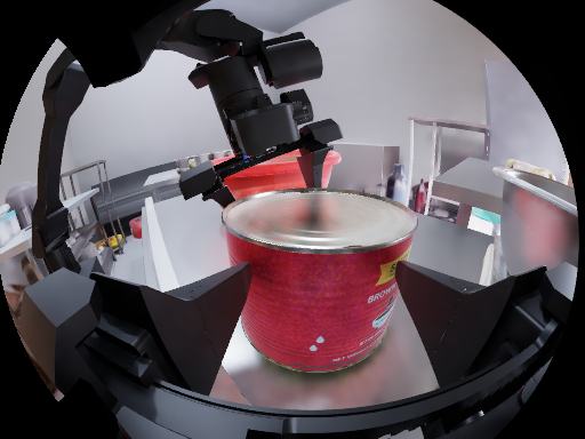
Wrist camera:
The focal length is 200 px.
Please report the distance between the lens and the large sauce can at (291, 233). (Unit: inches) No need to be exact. 5
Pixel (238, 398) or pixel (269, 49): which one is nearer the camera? pixel (238, 398)
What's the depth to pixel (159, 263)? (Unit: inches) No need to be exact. 11
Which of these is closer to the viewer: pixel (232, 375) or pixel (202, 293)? pixel (202, 293)
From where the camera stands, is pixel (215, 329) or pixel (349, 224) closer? pixel (215, 329)
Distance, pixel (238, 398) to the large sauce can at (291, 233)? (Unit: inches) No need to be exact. 5
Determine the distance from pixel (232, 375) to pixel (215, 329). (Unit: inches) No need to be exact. 5
